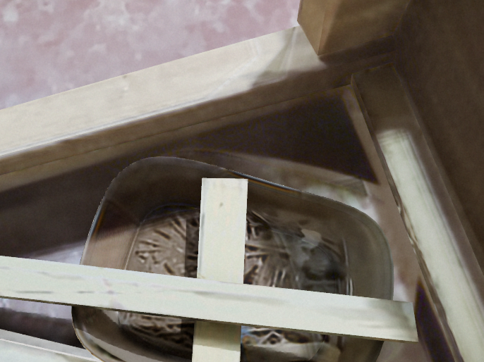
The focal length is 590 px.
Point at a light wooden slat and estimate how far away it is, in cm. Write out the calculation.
Position in the image: (220, 195)
Opposite edges: (199, 229), (245, 231)
Apparent size = √((245 − 199)² + (231 − 229)²) = 46 px
Physical size ≈ 3.3 cm
Distance from the camera = focal length × physical size ÷ apparent size = 590 × 3.3 ÷ 46 = 42.3 cm
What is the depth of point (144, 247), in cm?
48.4
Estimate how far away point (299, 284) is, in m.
0.476
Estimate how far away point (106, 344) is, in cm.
41.5
